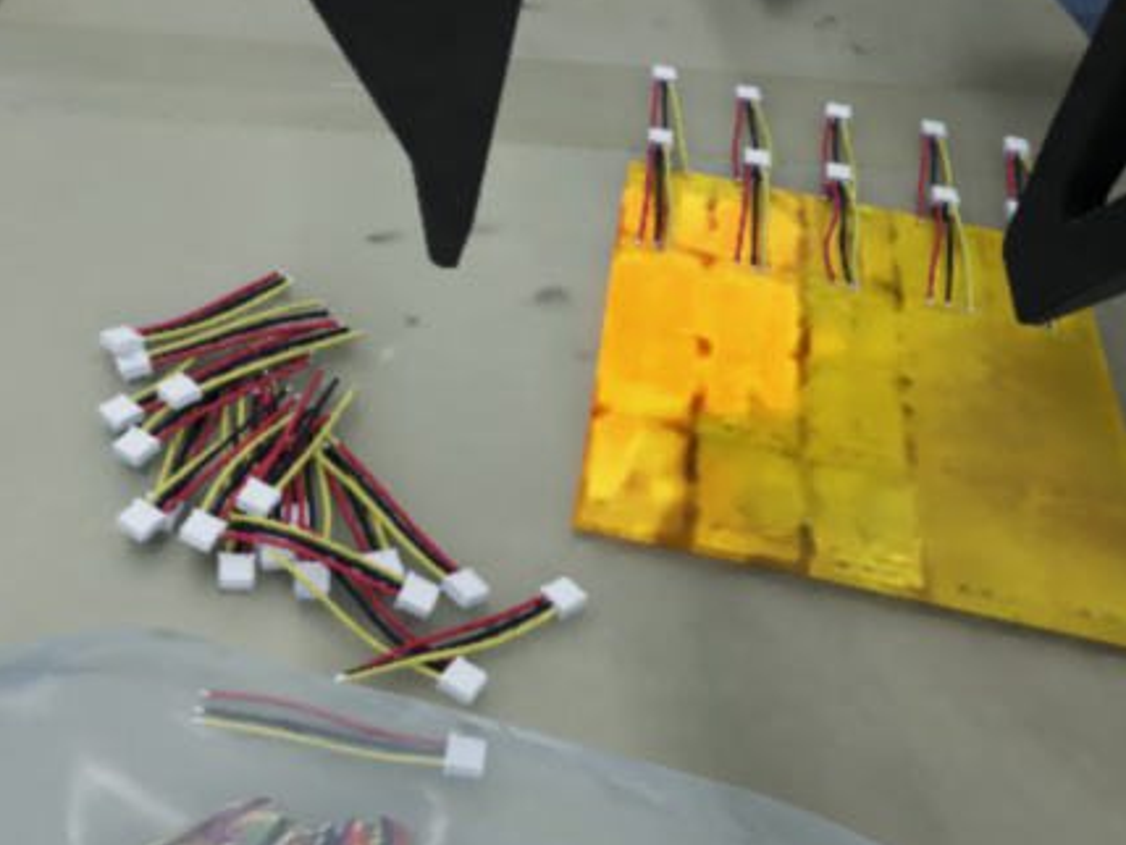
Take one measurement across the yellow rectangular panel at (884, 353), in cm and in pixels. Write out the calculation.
True span ≈ 11.8 cm
Opposite edges: (609, 294), (1117, 403)
Span in the image = √((1117 − 609)² + (403 − 294)²) = 520 px
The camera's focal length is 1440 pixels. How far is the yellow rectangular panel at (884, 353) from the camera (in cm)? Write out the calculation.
Depth = focal length × true span / span in the image = 1440 × 11.8 / 520 = 32.7 cm
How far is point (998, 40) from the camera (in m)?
0.463
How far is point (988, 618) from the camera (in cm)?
28.2
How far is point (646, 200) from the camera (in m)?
0.366
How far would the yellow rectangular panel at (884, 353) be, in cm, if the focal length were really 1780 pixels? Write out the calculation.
Depth = focal length × true span / span in the image = 1780 × 11.8 / 520 = 40.4 cm
